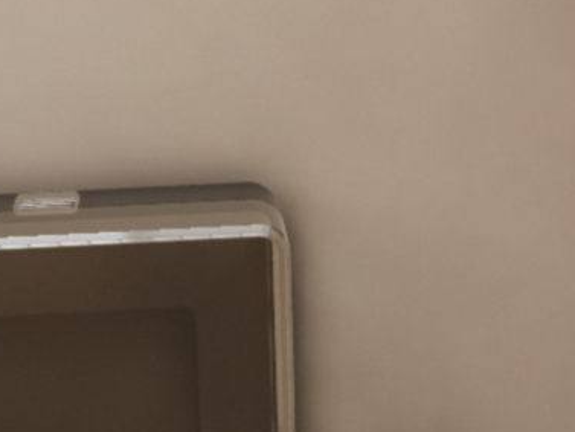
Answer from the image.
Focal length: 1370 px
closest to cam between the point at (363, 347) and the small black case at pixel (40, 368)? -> The small black case at pixel (40, 368).
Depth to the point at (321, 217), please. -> 14.1 cm.
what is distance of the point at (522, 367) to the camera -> 14.8 cm.
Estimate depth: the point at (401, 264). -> 14.3 cm.
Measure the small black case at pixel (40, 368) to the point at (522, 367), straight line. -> 5.3 cm.
